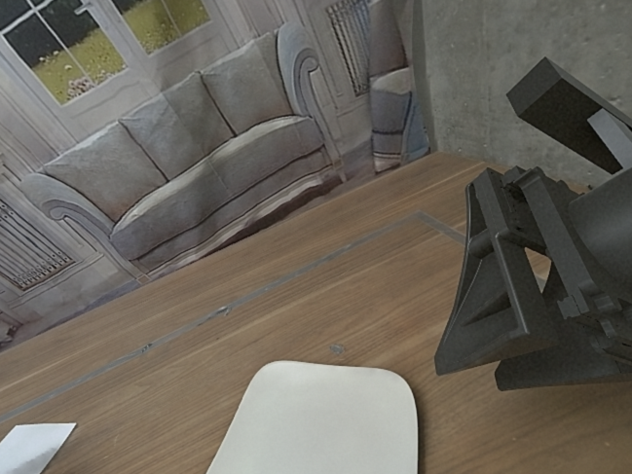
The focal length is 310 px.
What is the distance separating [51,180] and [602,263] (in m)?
0.859

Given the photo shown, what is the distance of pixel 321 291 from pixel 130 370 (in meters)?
0.361

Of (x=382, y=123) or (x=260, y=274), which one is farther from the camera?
(x=382, y=123)

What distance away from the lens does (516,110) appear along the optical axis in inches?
7.33

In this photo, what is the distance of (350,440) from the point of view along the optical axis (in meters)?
0.308

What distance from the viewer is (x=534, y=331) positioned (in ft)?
0.432

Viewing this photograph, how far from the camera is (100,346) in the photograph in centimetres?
62.0

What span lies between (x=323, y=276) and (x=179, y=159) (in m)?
0.419

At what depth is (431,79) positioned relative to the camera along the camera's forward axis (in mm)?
790

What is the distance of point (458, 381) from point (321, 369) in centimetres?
15.4

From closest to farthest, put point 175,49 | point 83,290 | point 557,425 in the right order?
point 557,425 < point 175,49 < point 83,290

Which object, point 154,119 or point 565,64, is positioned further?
point 154,119

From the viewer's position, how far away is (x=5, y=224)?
647mm

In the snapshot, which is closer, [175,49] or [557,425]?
[557,425]

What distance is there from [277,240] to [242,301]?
0.667ft

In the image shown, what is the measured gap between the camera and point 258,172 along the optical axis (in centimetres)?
79.0

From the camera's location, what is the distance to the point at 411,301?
44.2cm

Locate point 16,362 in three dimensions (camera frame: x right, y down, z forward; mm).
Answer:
(-688, 289, 682)

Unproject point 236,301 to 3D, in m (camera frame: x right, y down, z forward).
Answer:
(-0.156, 0.126, 0.590)

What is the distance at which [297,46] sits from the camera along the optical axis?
0.679 meters

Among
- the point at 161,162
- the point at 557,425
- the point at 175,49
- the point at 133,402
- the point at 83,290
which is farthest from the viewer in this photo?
the point at 83,290

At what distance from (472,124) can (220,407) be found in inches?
29.93

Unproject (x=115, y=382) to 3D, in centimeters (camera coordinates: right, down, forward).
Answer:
(-34.4, 24.9, 51.1)
